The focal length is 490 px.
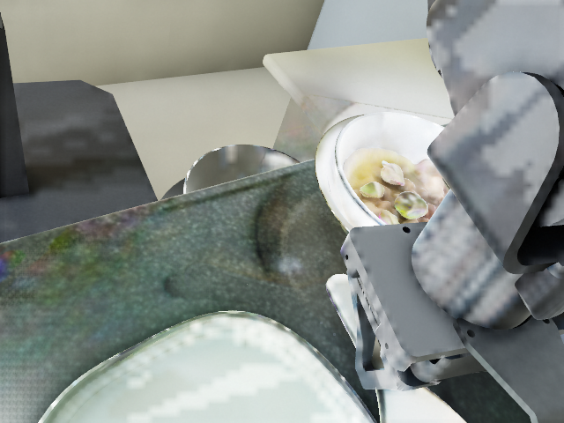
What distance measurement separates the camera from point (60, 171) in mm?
1001

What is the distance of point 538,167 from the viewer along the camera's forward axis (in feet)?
0.465

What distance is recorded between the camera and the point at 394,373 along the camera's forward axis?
21.5 centimetres

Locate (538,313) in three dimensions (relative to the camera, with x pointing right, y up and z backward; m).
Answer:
(0.095, -0.037, -0.181)

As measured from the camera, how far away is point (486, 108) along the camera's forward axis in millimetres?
159

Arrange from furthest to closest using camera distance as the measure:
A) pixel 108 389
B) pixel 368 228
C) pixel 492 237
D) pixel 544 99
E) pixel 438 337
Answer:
pixel 108 389
pixel 368 228
pixel 438 337
pixel 492 237
pixel 544 99

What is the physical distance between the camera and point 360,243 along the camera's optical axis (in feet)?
0.723

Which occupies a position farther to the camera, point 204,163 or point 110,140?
point 110,140

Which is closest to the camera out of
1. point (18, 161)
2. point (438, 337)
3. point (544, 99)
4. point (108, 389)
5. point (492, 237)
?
point (544, 99)

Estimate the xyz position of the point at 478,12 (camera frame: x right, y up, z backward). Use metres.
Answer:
(0.069, 0.069, -0.172)

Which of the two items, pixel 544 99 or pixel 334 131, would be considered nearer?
pixel 544 99

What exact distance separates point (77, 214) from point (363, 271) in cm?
85.0

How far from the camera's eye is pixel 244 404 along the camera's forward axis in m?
0.289

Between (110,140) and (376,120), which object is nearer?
(376,120)

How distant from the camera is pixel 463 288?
193 millimetres

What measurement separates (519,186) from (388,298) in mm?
75

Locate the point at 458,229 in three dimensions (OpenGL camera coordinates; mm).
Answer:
(67, -7, -187)

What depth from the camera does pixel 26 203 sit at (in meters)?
0.931

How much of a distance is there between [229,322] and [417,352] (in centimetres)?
15.4

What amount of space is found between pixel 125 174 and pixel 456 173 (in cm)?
95.7

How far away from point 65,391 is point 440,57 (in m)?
0.242

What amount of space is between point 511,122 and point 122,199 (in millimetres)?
935

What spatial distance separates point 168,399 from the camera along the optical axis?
0.278 metres
